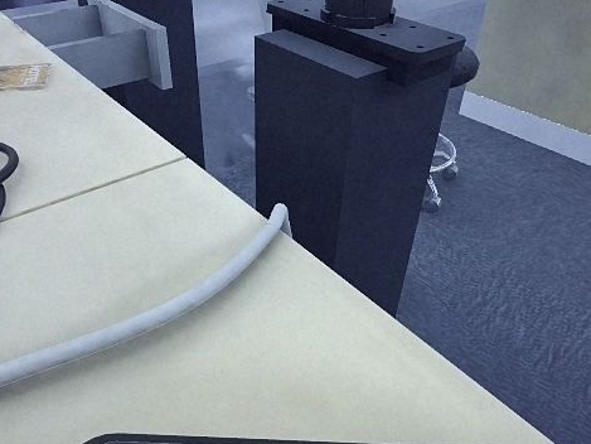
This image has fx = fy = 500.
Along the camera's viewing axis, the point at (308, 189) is 52.2 cm out.
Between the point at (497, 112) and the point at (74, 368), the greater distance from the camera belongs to the point at (497, 112).
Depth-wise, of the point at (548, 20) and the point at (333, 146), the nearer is the point at (333, 146).
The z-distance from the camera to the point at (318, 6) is 51.0 cm.
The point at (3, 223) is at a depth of 26.3 cm.
